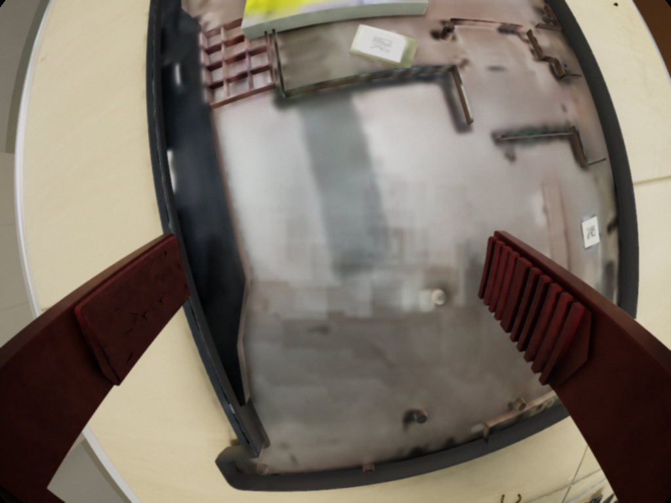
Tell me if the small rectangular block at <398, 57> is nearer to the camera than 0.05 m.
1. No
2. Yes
1.
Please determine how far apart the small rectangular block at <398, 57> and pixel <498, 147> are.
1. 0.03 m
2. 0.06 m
2.
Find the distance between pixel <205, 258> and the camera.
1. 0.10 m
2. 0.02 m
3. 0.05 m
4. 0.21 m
1.
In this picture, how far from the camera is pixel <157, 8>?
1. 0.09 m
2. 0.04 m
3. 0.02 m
1.
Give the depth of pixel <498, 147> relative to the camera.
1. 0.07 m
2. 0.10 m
2.
